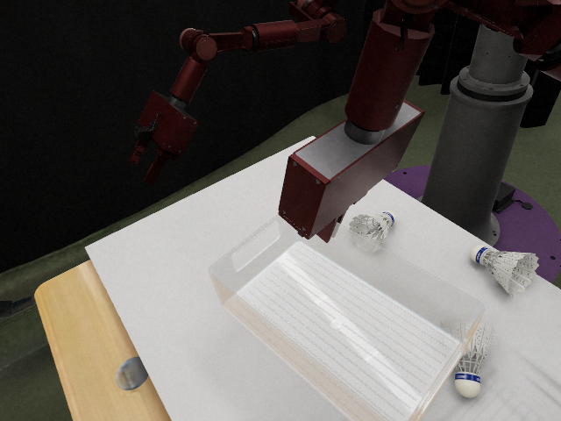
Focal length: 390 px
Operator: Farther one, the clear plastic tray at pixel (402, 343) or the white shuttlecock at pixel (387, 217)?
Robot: white shuttlecock
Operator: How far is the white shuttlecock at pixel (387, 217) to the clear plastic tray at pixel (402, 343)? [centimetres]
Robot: 23
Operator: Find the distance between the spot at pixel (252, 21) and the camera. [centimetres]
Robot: 165
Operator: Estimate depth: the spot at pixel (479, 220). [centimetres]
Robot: 99
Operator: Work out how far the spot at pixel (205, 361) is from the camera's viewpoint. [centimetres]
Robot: 49
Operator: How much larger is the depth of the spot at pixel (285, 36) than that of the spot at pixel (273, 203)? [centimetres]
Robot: 21
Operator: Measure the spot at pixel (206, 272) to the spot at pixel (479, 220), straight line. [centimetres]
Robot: 74
